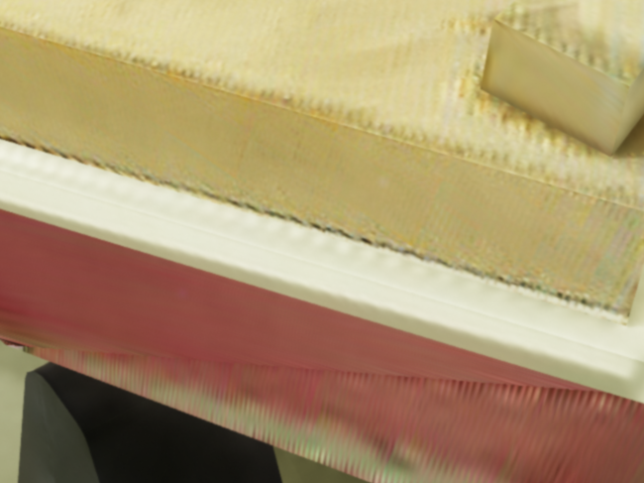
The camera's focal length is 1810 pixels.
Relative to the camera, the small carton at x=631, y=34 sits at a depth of 36.8 in.
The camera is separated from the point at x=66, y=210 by 39.5 in.
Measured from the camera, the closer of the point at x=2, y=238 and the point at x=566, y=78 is the point at x=566, y=78.
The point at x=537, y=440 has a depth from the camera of 41.6 in.
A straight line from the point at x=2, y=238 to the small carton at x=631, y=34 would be 15.8 in long.
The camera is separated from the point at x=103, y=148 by 39.3 in.
